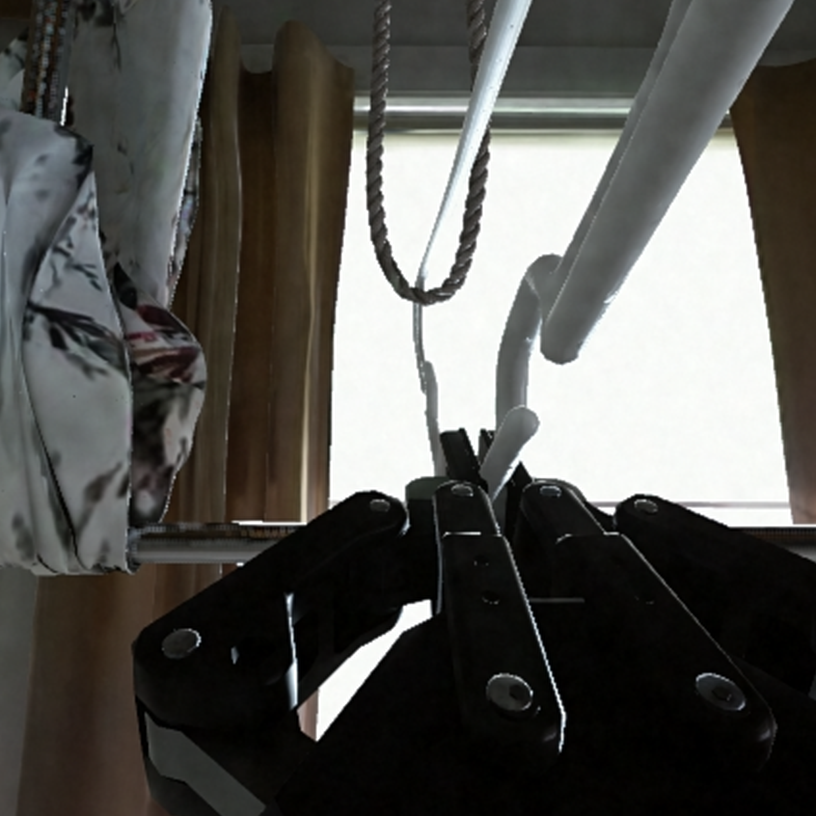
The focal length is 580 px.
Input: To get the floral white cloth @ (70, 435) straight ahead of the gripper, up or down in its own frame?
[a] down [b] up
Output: a
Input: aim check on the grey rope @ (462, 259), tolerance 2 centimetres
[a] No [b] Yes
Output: a
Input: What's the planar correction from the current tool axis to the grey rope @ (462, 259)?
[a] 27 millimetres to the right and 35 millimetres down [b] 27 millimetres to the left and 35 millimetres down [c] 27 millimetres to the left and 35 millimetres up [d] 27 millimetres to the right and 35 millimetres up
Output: d
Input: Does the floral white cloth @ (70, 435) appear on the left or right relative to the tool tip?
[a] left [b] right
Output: a
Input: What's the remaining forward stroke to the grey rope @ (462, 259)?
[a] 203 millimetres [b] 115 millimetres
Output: a
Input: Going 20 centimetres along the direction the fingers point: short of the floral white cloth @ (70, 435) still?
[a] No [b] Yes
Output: a
